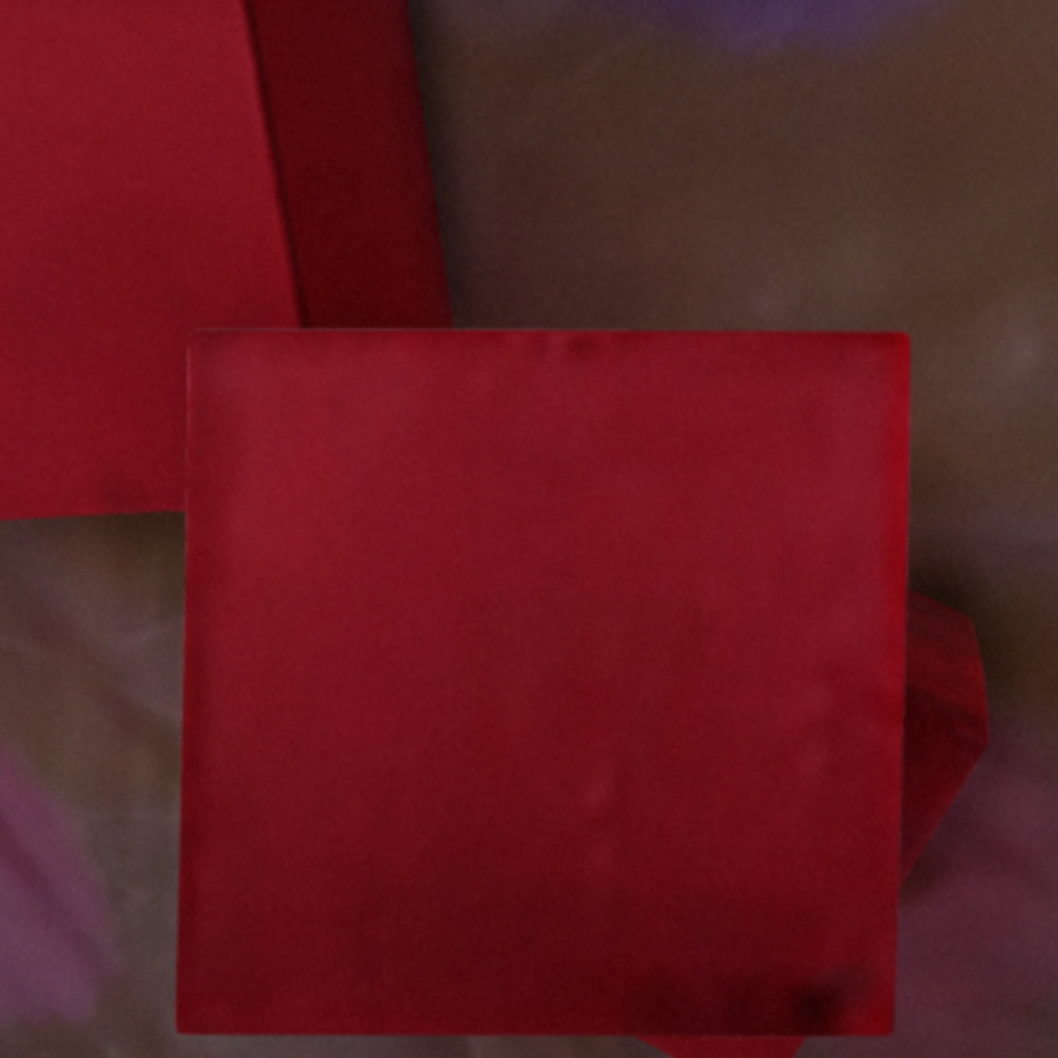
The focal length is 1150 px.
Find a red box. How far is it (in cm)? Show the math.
Pixel: (677, 576)
Endpoints: (183, 681), (905, 685)
Span in pixels = sqrt((905 - 183)^2 + (685 - 681)^2) = 722 px
Real span: about 6.7 cm
Depth = focal length * real span / span in pixels = 1150 * 6.7 / 722 = 10.7 cm
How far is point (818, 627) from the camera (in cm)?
10.5
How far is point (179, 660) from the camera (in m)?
0.237
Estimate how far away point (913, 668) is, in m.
0.160
